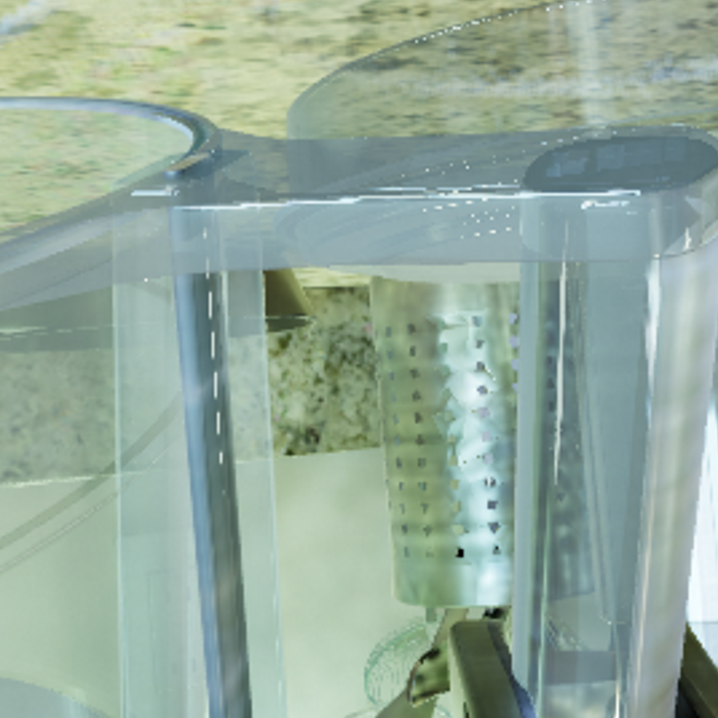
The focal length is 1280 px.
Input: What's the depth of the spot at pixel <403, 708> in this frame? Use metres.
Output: 0.647 m.
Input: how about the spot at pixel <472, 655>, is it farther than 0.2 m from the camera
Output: No.
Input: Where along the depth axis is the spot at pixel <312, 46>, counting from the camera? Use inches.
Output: 10.2 in.
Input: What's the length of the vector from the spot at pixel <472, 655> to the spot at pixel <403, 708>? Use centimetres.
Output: 51.3 cm.
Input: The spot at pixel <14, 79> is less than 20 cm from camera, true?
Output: No.
